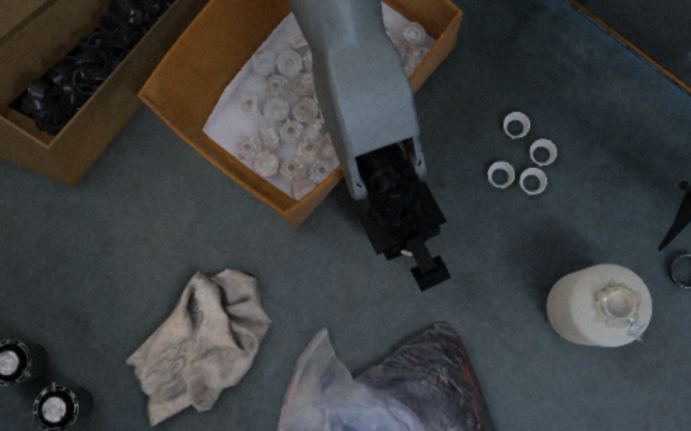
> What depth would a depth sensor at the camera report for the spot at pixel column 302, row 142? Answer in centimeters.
The photo places the spot at pixel column 302, row 142 at a depth of 112.7 centimetres.
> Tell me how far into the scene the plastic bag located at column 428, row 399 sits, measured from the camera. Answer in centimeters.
The photo places the plastic bag located at column 428, row 399 at a depth of 102.4 centimetres.
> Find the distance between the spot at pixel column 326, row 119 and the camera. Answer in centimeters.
The camera sees the spot at pixel column 326, row 119 at a depth of 88.6 centimetres.
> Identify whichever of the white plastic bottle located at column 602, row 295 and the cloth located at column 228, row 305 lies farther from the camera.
Of the white plastic bottle located at column 602, row 295 and the cloth located at column 228, row 305, the camera is farther from the cloth.
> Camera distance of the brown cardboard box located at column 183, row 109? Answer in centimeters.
The photo places the brown cardboard box located at column 183, row 109 at a depth of 111.4 centimetres.
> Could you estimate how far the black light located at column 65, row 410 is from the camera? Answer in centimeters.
The depth of the black light located at column 65, row 410 is 105.3 centimetres.
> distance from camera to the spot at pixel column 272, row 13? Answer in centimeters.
The spot at pixel column 272, row 13 lies at roughly 114.5 centimetres from the camera.
